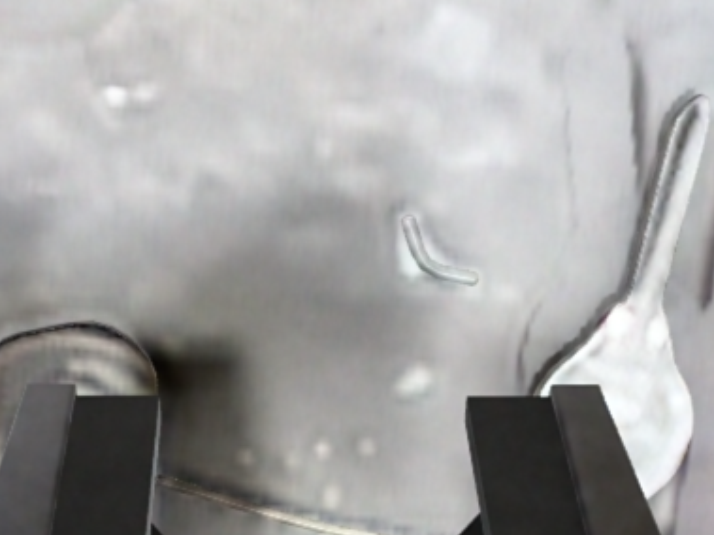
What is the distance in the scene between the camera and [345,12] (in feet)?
0.616

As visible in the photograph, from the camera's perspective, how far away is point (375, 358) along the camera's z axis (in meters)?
0.195

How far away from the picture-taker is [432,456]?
198 millimetres

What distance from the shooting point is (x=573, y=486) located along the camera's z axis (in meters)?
0.127

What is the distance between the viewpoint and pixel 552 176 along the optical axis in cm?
19.5

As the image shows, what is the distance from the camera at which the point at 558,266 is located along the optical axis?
197 mm

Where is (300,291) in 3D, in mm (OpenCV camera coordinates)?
(-7, 3, 192)

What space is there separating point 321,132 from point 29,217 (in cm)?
3.7

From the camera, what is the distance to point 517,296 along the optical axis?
19.6cm

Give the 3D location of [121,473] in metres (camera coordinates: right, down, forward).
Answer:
(-0.020, 0.017, 0.126)

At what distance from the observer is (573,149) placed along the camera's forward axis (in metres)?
0.195

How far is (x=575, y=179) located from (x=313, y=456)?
4.8cm

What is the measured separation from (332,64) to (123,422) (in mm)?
70

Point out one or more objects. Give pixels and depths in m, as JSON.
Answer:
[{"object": "silver key", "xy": [618, 364], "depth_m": 0.196}]
